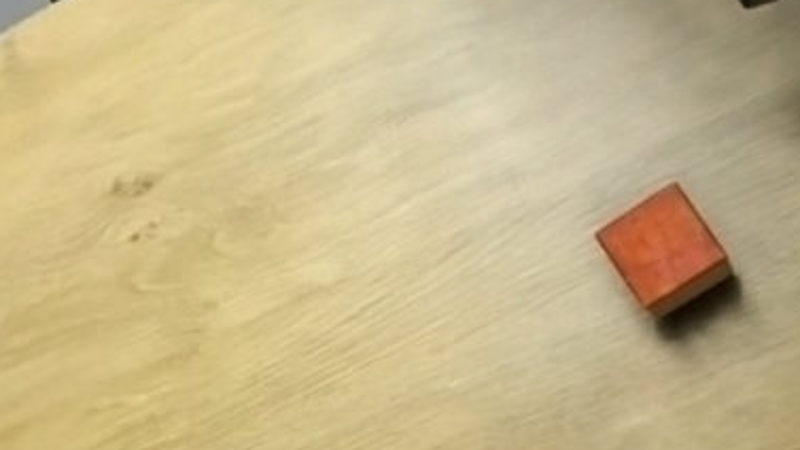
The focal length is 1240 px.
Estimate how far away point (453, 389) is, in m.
0.58
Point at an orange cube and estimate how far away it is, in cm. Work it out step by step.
Position in the image: (667, 272)
Edge pixels: (623, 279), (706, 224)
Apparent span = √((706 - 623)² + (279 - 224)²) = 100 px
Real span ≈ 3.9 cm
Depth = focal length · real span / apparent span = 1240 · 3.9 / 100 = 48.4 cm
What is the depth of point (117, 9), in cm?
66.9
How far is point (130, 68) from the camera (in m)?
0.66
